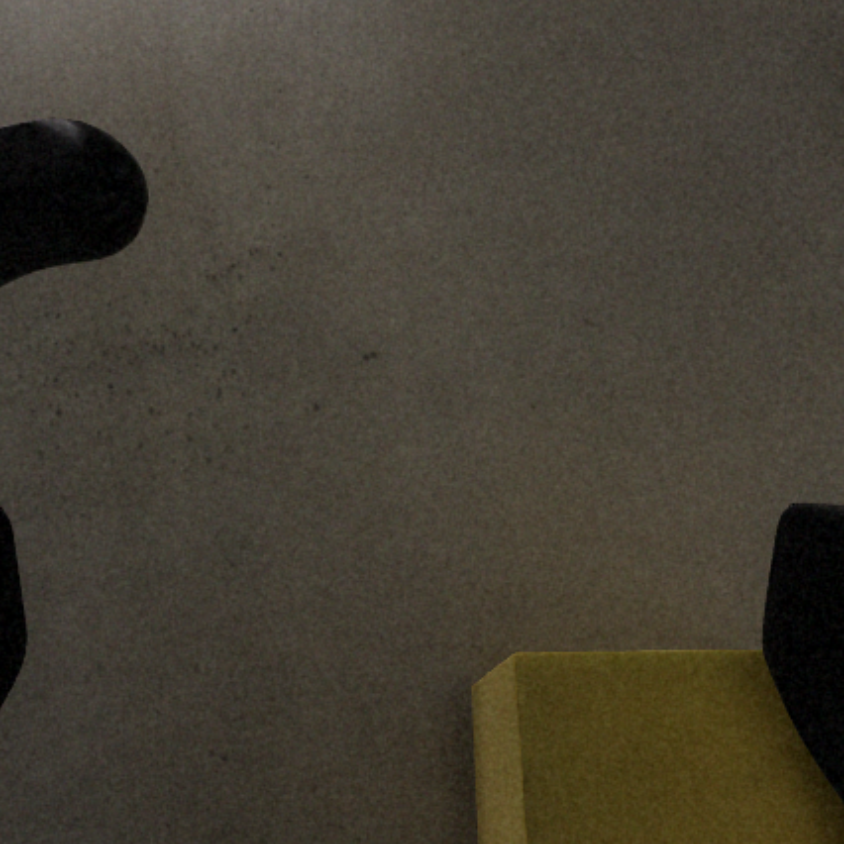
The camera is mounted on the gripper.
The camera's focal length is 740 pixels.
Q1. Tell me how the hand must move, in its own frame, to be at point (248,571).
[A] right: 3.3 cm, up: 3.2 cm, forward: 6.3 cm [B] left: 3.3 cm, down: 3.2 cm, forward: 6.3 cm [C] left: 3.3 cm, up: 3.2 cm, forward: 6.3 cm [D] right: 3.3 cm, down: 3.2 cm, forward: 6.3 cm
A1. B

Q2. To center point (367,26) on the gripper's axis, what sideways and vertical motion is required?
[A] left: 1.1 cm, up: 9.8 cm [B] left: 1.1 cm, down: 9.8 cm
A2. A

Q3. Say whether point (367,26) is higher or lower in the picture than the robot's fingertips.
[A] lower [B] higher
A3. B

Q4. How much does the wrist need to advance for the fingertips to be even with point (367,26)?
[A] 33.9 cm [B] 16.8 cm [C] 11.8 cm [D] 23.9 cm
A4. B

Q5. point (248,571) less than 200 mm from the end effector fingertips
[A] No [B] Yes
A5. B

